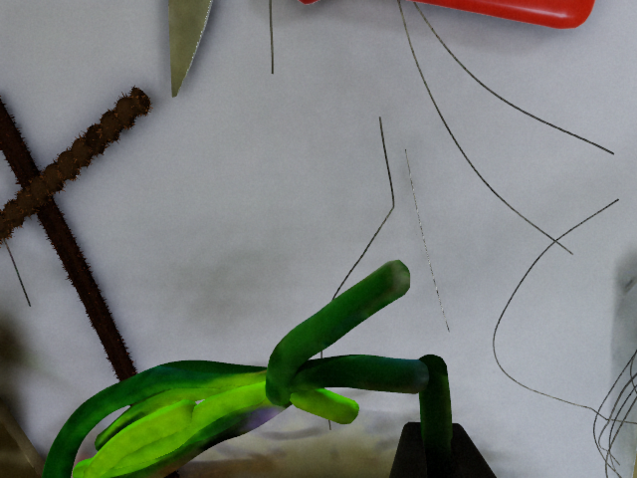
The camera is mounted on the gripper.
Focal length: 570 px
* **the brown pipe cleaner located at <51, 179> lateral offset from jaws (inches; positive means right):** -5.1
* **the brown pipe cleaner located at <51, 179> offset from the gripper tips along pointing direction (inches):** 4.0
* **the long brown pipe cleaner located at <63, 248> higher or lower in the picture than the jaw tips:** higher
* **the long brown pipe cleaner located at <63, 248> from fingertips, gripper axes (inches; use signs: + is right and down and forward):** (-5.4, 0.5, 4.3)
